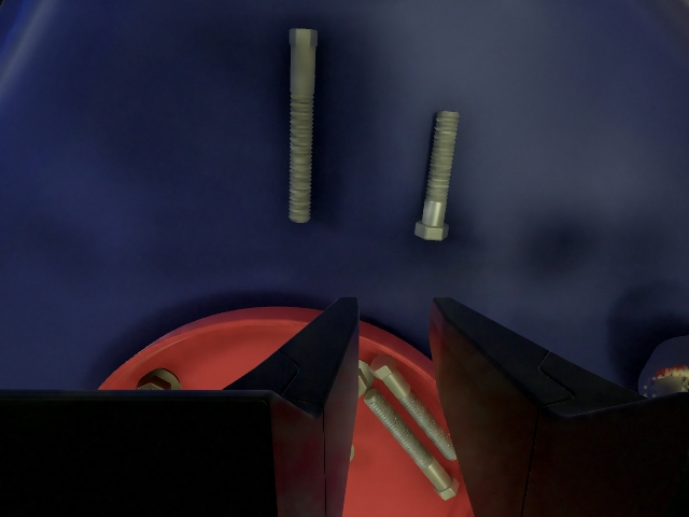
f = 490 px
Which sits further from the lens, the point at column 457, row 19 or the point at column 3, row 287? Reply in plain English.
The point at column 3, row 287 lies farther out.
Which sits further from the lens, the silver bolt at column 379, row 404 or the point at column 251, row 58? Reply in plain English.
The silver bolt at column 379, row 404 lies farther out.
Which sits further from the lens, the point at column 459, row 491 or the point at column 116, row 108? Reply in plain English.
The point at column 459, row 491 lies farther out.
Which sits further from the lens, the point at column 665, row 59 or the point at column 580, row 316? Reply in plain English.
The point at column 580, row 316 lies farther out.
